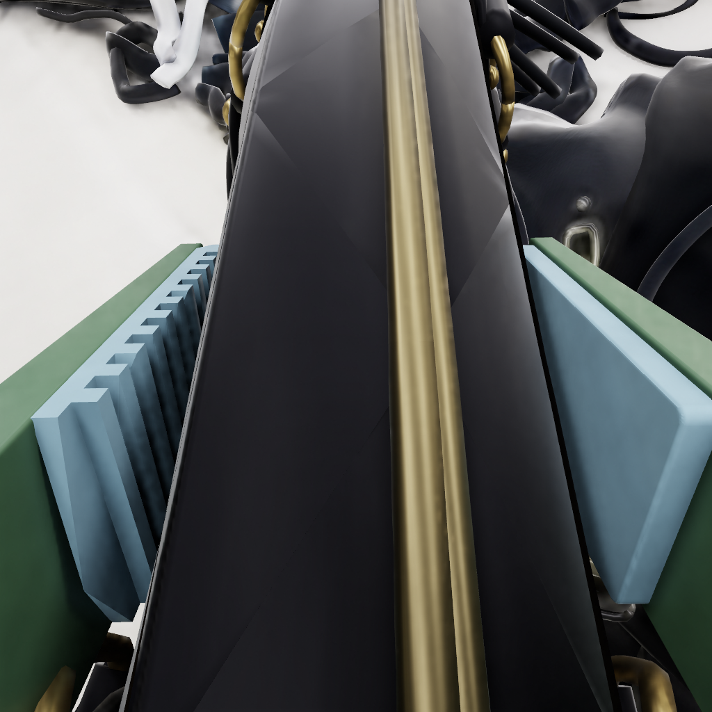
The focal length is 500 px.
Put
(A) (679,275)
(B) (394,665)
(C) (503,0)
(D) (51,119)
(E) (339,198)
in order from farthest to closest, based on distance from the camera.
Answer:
(D) (51,119)
(A) (679,275)
(C) (503,0)
(E) (339,198)
(B) (394,665)

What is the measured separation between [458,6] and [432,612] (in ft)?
0.354

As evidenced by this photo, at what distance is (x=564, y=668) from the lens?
0.125ft

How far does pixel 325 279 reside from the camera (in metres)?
0.046

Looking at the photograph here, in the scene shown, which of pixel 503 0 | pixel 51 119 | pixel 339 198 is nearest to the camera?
pixel 339 198

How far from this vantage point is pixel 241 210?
0.165 ft

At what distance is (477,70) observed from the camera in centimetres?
8.6

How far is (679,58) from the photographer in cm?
48.9

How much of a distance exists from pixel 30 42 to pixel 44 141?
0.643 ft

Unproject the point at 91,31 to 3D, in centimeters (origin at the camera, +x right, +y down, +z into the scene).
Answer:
(-31.8, -39.0, 59.7)

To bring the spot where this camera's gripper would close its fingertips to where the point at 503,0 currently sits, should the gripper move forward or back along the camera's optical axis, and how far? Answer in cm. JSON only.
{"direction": "forward", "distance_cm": 3.3}

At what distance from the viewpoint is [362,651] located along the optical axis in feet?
0.105

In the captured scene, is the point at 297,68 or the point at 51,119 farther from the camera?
the point at 51,119

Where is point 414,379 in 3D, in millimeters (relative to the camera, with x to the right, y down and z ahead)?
(5, 2, 41)

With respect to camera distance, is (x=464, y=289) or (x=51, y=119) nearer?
(x=464, y=289)

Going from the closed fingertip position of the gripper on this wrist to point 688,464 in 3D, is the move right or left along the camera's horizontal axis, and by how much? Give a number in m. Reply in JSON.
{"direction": "right", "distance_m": 0.024}

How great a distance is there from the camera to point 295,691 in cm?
3.0

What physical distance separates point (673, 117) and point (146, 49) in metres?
0.552

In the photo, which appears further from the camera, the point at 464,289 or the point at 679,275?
the point at 679,275

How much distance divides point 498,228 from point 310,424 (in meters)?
0.040

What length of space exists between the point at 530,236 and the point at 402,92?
8.85 inches

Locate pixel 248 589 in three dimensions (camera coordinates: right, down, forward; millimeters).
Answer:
(-7, 16, 33)

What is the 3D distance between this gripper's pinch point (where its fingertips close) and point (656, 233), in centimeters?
24.3

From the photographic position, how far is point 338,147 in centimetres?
5.6

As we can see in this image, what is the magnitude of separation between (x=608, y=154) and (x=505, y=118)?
19.4 centimetres

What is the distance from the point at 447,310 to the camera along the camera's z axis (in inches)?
1.82

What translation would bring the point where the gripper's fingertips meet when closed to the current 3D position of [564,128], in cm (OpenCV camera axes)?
(11.5, -11.9, 19.4)
